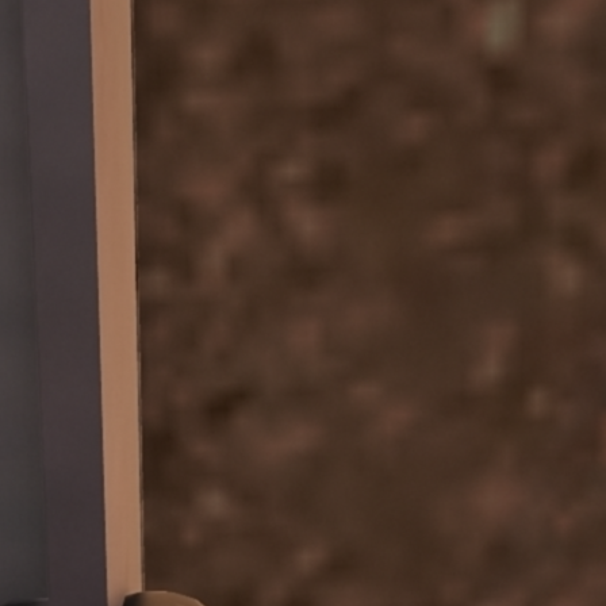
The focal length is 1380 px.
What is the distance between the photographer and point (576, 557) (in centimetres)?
12.0

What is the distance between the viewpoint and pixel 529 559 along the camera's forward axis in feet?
0.393

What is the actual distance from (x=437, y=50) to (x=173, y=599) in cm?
5.3

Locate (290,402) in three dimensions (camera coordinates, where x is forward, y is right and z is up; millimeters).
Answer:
(114, -1, -8)

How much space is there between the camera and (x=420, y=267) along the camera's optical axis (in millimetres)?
111

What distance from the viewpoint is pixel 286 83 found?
10.5 cm

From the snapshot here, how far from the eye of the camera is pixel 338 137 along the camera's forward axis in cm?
10.7

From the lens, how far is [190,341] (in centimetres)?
11.2

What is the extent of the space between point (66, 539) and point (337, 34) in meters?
0.059

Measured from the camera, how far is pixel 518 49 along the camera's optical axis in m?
0.105

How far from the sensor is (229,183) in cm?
10.7

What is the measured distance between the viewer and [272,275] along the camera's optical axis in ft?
0.362

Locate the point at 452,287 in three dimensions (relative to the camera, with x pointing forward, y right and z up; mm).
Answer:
(111, 12, 1)

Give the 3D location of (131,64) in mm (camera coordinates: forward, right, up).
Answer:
(71, -9, 12)
